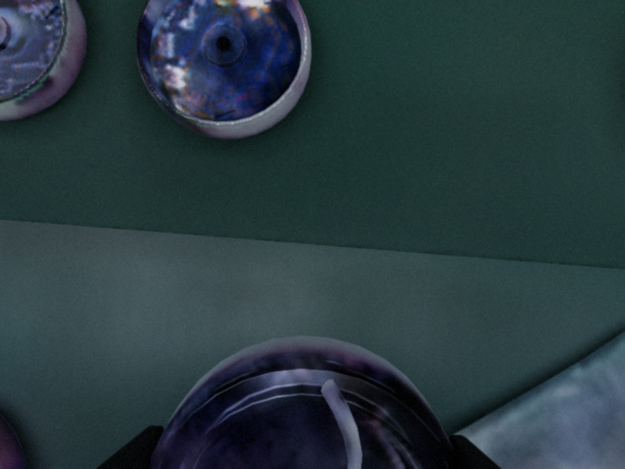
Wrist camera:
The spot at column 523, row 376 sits 182 mm from the camera.
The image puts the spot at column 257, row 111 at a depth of 177 mm.
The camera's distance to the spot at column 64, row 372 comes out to 181 mm.
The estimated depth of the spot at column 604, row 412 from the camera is 173 mm.
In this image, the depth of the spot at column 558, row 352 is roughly 182 mm.
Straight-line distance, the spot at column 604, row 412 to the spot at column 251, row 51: 185 mm.
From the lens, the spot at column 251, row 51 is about 179 mm away.
